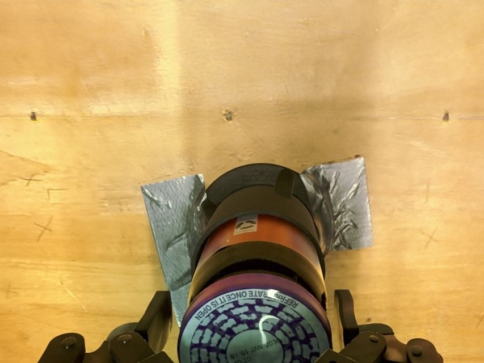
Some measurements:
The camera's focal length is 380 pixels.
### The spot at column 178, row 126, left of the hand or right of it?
Left

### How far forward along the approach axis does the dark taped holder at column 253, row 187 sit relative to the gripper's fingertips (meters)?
About 0.068 m

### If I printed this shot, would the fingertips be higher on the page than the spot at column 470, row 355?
Yes

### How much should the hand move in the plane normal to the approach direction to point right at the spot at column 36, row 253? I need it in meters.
0.173 m left; 0.011 m down

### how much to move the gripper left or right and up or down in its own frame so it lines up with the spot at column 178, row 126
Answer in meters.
0.056 m left; 0.087 m up

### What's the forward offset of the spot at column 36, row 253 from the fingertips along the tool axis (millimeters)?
About 83 mm

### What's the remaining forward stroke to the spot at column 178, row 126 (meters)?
About 0.079 m

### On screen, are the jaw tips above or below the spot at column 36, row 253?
Below

